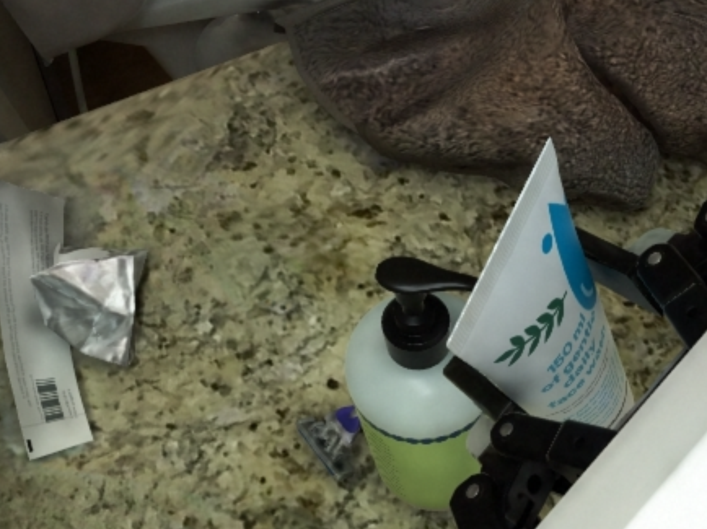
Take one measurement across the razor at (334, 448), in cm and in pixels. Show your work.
Real size ≈ 3.4 cm
Opposite edges: (325, 415), (343, 478)
Apparent size = √((343 - 325)² + (478 - 415)²) = 66 px
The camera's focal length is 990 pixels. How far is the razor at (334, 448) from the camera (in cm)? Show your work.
Depth = focal length · real size / apparent size = 990 · 3.4 / 66 = 51.0 cm
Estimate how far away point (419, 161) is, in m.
0.591
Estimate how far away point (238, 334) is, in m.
0.553
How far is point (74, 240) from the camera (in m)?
0.587
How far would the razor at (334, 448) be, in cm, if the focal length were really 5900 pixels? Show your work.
Depth = focal length · real size / apparent size = 5900 · 3.4 / 66 = 303.9 cm
